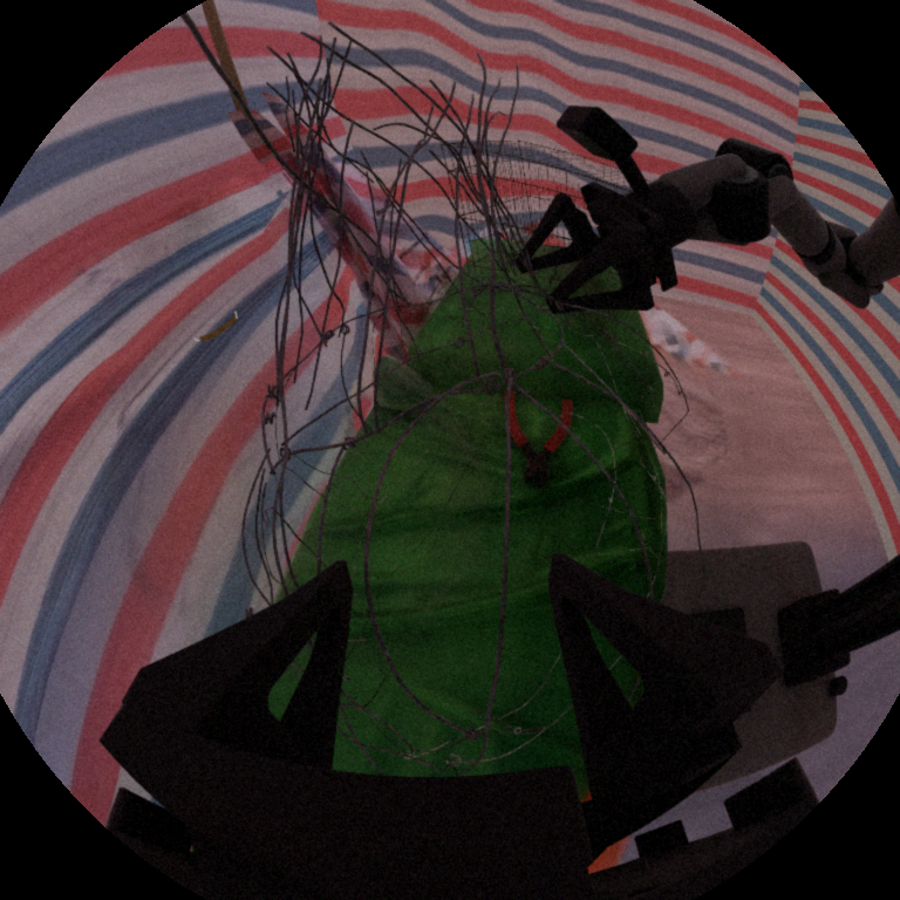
How far left/right, up/down and in/out from the fingertips is point (638, 226)? The move is 4.9 inches right, 5.8 inches up and 5.0 inches forward.
How far left/right, up/down and in/out from the fingertips is point (631, 203)? The move is 5.2 inches right, 6.7 inches up and 5.8 inches forward.
If the end effector travels 28 inches straight along where it's pointed, does it stop short of the red handled pliers at (538, 465)? no
Point (496, 433) sideways from the fingers: how far? Estimate: 3.1 inches right.
Which direction, left or right, aligns the end effector with the red handled pliers at (538, 465)? The red handled pliers at (538, 465)? right.
How far in front of the end effector tip, along its axis, is point (496, 433)? That'd be 15.4 inches.
